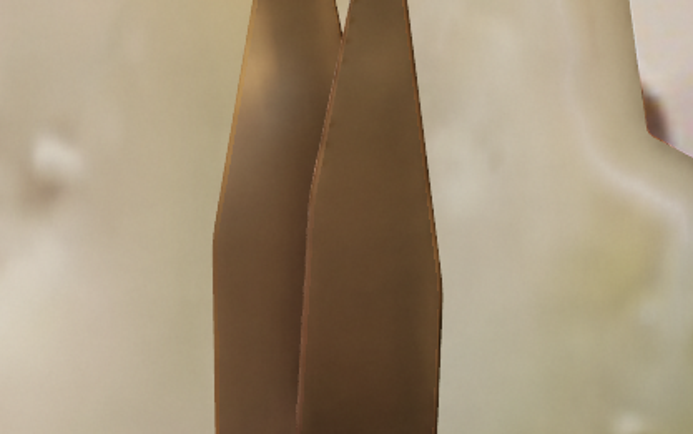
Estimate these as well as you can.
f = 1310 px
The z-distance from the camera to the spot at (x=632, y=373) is 30.0 cm.
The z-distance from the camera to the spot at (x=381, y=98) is 11.8 cm.
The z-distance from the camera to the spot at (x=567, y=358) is 30.0 cm.
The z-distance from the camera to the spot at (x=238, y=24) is 29.5 cm.
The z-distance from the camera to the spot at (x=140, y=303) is 30.0 cm.
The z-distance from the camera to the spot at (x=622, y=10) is 29.4 cm.
